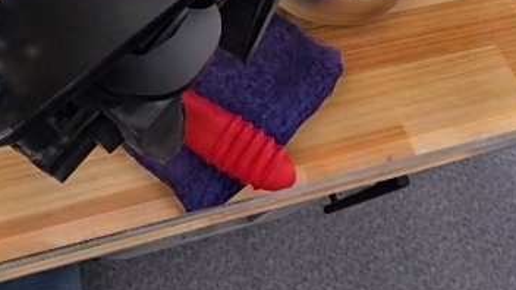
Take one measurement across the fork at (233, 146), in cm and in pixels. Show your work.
True size ≈ 2.3 cm
Edge pixels: (218, 171), (249, 121)
Size in the image = √((249 − 218)² + (171 − 121)²) = 59 px
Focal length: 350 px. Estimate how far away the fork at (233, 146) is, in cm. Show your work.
Distance = focal length × true size / size in the image = 350 × 2.3 / 59 = 13.6 cm
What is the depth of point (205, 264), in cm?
71.1
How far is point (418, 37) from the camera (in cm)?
18.4
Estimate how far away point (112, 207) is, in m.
0.148
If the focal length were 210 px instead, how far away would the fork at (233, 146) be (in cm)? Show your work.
Distance = focal length × true size / size in the image = 210 × 2.3 / 59 = 8.2 cm
